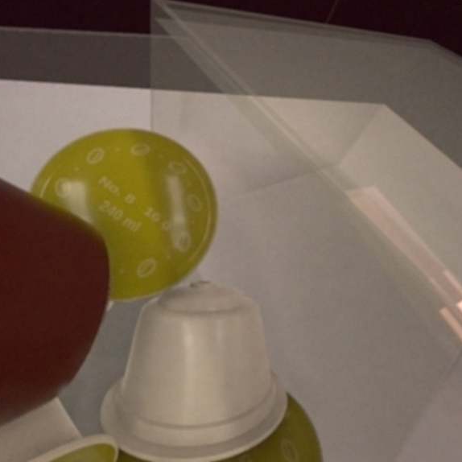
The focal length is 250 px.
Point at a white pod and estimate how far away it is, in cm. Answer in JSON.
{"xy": [201, 371], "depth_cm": 6.4}
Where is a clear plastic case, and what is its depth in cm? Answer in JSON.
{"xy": [377, 99], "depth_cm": 7.0}
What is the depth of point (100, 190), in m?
0.075
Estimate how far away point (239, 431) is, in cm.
6.2
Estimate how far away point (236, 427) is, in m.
0.062
